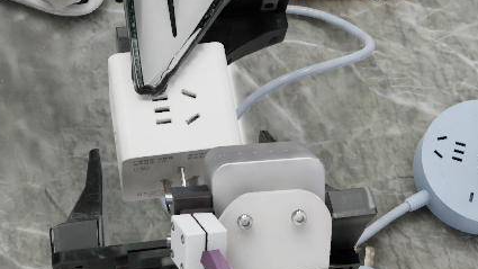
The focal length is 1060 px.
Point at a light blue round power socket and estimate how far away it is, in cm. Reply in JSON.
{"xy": [452, 186], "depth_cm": 78.3}
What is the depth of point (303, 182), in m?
0.39
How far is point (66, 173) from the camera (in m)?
0.82
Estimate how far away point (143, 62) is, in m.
0.52
